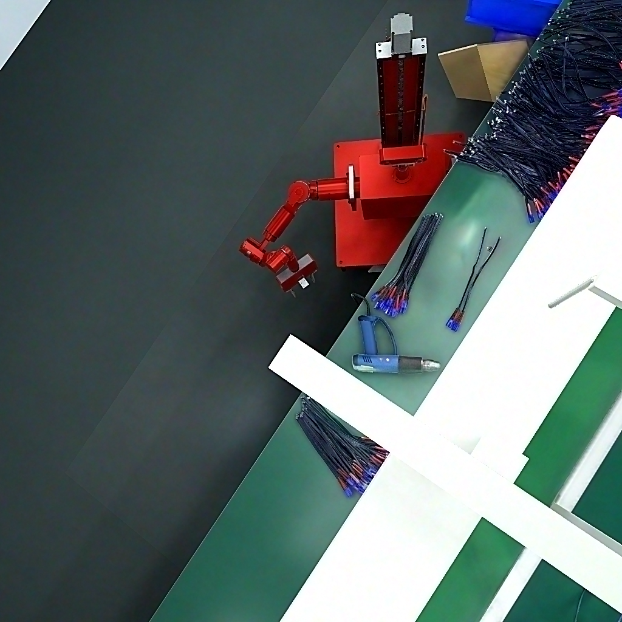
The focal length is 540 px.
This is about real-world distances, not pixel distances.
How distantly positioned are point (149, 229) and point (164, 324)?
501mm

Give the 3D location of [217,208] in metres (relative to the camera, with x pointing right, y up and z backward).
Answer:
(-0.468, 0.514, -2.732)

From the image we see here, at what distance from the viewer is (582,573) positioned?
47.2cm

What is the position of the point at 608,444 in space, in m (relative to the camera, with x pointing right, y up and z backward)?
(0.877, -0.393, -1.604)

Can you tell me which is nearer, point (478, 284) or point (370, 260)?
point (478, 284)

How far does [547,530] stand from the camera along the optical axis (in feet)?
1.579

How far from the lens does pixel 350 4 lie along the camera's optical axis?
279.8 centimetres

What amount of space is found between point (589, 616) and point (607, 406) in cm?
59.7

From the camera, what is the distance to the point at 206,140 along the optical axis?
9.191 ft

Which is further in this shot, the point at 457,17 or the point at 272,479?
the point at 457,17

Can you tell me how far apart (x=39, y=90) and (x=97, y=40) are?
42.6cm

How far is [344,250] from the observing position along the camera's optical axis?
7.625 feet

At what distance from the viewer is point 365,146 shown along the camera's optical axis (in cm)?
238.4

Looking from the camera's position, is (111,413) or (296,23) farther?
(296,23)

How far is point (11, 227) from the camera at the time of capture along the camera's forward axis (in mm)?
2897

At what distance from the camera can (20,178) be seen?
2.936m

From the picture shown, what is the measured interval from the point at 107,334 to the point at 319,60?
1.756 m
